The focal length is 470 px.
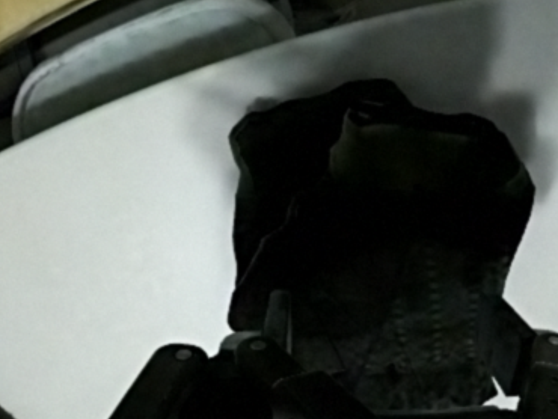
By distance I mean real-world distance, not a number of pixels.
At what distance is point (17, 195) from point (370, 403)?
21.9cm

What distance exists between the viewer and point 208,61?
1.552 ft

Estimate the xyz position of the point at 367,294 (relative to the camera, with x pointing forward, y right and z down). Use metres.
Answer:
(0.189, 0.036, 0.035)

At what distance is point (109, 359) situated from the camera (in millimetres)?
255

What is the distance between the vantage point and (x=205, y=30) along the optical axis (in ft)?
1.53

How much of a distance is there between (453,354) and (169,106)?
0.601ft

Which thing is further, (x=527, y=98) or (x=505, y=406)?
(x=505, y=406)

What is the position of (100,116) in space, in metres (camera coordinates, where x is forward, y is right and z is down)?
(0.227, -0.092, -0.048)

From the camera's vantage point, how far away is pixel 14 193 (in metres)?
0.24

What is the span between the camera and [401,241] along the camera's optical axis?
0.18 metres

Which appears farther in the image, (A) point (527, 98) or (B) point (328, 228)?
(A) point (527, 98)

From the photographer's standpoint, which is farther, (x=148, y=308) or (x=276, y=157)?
(x=148, y=308)

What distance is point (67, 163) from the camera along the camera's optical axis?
0.764 ft

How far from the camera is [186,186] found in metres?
0.23

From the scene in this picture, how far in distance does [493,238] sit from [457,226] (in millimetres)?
18

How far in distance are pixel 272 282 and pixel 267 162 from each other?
0.163 ft

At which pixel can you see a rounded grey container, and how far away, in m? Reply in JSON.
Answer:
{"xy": [264, 17], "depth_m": 0.465}

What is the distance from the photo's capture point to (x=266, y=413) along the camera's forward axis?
114 mm
